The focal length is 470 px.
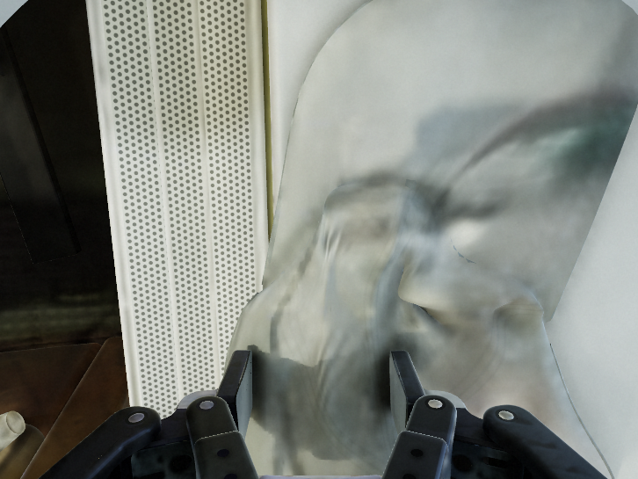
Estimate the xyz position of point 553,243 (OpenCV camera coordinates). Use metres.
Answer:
(0.096, 0.001, 0.195)

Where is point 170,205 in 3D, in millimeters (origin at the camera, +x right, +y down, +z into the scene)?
(-111, -26, 355)

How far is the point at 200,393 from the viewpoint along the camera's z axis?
0.506 feet

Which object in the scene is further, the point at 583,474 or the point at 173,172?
the point at 173,172

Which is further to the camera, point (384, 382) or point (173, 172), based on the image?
point (173, 172)

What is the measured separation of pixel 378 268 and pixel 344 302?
17mm

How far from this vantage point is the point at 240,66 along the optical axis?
0.343 m

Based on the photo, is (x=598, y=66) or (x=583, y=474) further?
(x=598, y=66)

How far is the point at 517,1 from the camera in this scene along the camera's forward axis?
16.3 cm

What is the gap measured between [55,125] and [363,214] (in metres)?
0.896

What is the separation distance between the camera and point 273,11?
0.179m

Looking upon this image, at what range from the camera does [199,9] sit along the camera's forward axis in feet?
1.083

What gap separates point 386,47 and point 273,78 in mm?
45

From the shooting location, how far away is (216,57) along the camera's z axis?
0.339 meters

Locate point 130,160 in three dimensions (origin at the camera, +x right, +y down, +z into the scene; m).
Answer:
(-0.136, -0.057, 0.343)

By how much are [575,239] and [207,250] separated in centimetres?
25.8

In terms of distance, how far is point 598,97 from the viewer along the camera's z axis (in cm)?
17.8

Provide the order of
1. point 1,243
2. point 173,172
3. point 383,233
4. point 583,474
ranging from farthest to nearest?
1. point 1,243
2. point 173,172
3. point 383,233
4. point 583,474

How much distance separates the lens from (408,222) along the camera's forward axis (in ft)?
0.532

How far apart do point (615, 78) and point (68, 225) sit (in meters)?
0.842

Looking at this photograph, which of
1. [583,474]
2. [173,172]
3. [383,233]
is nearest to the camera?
[583,474]

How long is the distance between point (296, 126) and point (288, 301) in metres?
0.068

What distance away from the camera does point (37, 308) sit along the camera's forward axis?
3.089ft
